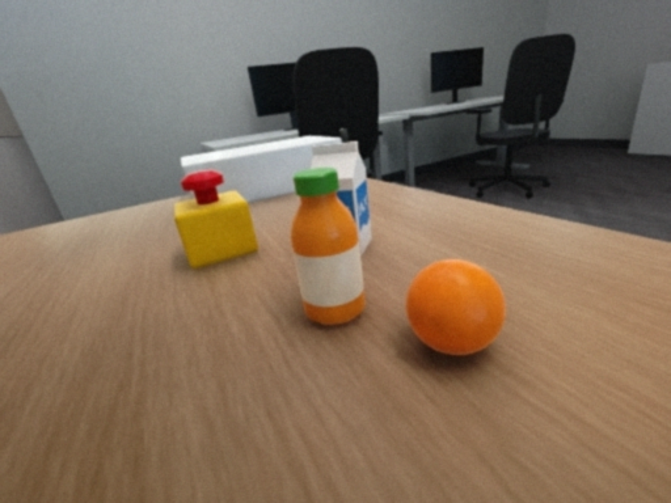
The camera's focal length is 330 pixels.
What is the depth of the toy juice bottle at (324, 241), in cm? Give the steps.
Actual span ≈ 9.7 cm
Edge pixels: (315, 167), (335, 324)
Span in the image = sqrt((335 - 315)^2 + (324 - 167)^2) = 158 px
Distance = focal length * actual span / span in the image = 330 * 9.7 / 158 = 20.3 cm
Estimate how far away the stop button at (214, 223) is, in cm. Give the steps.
Actual span ≈ 8.9 cm
Edge pixels: (199, 171), (225, 260)
Span in the image = sqrt((225 - 199)^2 + (260 - 171)^2) = 93 px
Distance = focal length * actual span / span in the image = 330 * 8.9 / 93 = 31.6 cm
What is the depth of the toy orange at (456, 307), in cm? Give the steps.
Actual span ≈ 4.7 cm
Edge pixels: (406, 307), (505, 307)
Span in the image = 505 - 406 = 99 px
Distance = focal length * actual span / span in the image = 330 * 4.7 / 99 = 15.7 cm
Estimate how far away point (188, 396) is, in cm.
17.4
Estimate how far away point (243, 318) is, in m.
0.23
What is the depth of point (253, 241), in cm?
33.8
